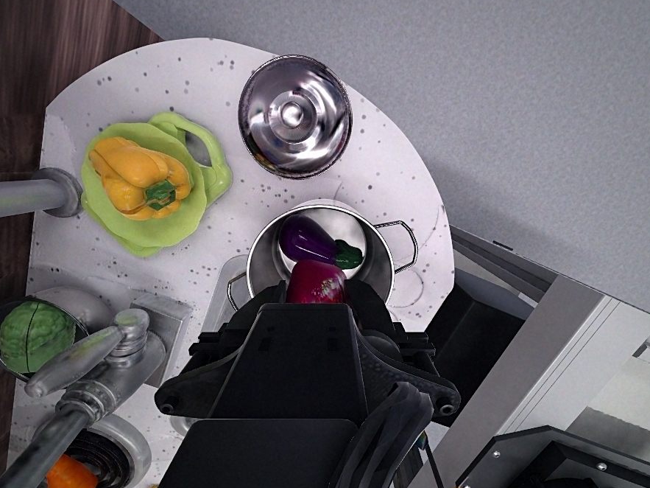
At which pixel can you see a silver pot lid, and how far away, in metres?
(278, 96), 0.160 metres

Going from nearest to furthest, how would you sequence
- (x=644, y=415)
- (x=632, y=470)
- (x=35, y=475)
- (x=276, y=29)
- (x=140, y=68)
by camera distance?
(x=35, y=475)
(x=140, y=68)
(x=632, y=470)
(x=644, y=415)
(x=276, y=29)

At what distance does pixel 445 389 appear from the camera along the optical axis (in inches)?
3.02

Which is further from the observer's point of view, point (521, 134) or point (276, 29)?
point (521, 134)

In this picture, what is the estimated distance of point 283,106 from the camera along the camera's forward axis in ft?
0.499

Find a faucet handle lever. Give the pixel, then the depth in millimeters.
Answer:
(71, 365), 151 millimeters

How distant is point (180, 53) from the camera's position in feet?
0.539

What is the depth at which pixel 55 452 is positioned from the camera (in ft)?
0.502

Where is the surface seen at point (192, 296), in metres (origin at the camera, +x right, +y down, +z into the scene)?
(-0.130, 0.050, 0.231)

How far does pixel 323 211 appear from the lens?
19.7cm

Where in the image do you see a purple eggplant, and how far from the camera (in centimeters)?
(314, 239), 18.5 centimeters

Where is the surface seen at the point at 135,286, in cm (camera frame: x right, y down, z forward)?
(-18.5, 4.0, 23.0)

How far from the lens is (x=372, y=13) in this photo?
56.5cm

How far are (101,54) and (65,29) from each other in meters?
0.029

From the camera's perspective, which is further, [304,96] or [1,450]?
[1,450]

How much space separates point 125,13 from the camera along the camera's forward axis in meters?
0.198

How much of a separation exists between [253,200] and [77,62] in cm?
18.5

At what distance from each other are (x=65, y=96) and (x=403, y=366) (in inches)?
11.74

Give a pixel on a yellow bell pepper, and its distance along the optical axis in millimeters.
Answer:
(124,163), 134 millimeters

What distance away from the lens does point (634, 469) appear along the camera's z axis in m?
0.244

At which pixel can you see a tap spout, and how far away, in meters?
[69,422], 0.163 meters

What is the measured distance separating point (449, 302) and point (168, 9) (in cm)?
100.3
